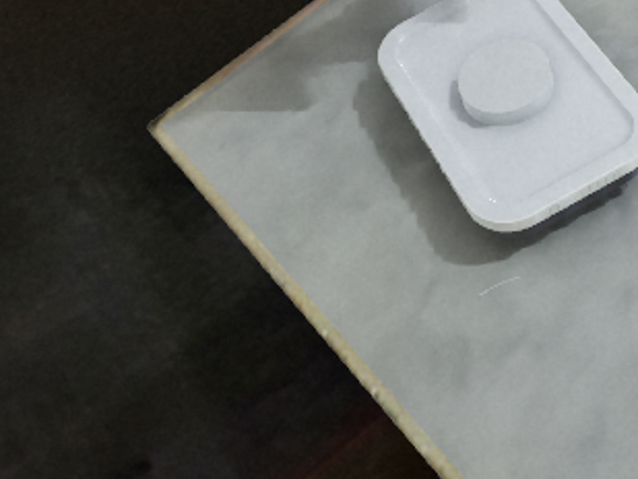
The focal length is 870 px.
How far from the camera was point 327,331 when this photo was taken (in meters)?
0.458

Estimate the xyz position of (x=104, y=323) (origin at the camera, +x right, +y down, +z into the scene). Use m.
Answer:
(-0.346, 0.140, 1.521)

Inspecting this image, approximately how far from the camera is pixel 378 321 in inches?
17.69

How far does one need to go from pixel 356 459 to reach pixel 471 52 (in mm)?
857

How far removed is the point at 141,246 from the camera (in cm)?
157.9

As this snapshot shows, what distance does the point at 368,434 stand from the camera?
124.0 centimetres

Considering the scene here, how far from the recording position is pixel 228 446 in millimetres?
1315

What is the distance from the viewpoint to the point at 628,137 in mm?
412

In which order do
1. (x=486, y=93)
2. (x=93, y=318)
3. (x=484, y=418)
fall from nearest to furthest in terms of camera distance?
(x=484, y=418)
(x=486, y=93)
(x=93, y=318)

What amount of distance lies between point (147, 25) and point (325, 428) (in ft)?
3.287

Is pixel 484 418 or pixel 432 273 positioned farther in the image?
pixel 432 273

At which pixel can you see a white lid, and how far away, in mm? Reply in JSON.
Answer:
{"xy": [490, 93], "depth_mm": 445}

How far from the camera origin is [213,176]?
542 millimetres

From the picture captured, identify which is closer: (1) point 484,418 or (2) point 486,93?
(1) point 484,418

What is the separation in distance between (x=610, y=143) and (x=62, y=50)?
1.691 meters

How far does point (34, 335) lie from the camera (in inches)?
61.47

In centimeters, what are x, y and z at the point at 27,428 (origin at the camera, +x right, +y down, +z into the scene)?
(-44.8, 30.0, 146.6)

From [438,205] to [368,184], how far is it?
0.046 m
